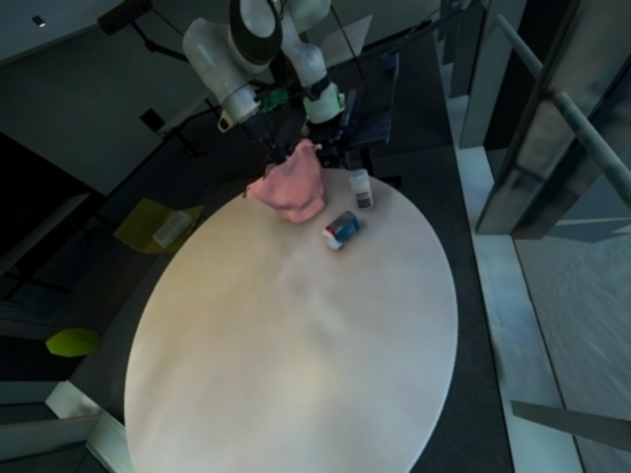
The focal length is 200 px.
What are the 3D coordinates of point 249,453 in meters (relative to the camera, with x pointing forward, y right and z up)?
(0.357, -0.117, -0.388)

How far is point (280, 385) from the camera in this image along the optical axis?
40.0cm

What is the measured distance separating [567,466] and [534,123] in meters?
1.388

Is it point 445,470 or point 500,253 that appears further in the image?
point 500,253

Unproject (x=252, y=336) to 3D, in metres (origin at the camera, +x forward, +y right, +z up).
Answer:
(0.479, -0.150, -0.240)

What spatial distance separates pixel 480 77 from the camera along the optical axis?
1.454m

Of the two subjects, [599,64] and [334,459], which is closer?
[334,459]

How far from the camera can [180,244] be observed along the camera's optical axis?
1.390 metres

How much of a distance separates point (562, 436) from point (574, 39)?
4.884ft

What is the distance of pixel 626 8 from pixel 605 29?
1.60 inches

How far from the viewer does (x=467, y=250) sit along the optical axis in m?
1.399

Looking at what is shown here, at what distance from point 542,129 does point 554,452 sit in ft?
4.396

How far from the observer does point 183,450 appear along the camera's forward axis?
1.299ft

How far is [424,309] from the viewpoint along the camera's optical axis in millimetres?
386

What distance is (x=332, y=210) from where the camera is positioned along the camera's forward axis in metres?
0.617

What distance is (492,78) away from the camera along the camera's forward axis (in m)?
1.444

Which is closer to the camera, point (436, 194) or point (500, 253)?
point (500, 253)
